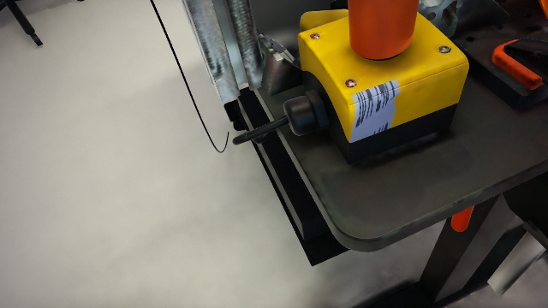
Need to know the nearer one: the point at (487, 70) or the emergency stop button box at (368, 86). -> The emergency stop button box at (368, 86) is nearer the lens.
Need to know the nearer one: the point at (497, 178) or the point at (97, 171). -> The point at (497, 178) is nearer the lens.
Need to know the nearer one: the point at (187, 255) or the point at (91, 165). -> The point at (187, 255) is nearer the lens.
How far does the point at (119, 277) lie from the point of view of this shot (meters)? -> Around 1.01 metres.
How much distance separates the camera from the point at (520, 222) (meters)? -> 0.95 metres or so.
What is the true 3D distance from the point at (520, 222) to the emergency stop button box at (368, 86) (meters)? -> roughly 0.97 metres
